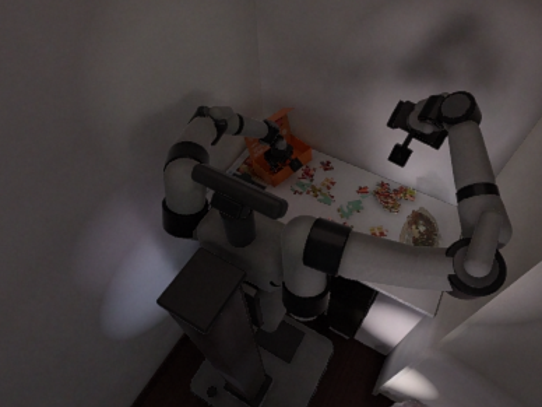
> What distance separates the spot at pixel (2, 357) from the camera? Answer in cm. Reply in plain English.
It's about 85.6 centimeters away.
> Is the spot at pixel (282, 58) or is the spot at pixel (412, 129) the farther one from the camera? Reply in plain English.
That would be the spot at pixel (282, 58).
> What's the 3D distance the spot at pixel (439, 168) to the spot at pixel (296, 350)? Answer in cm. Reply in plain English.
Estimated: 96.4 centimeters.
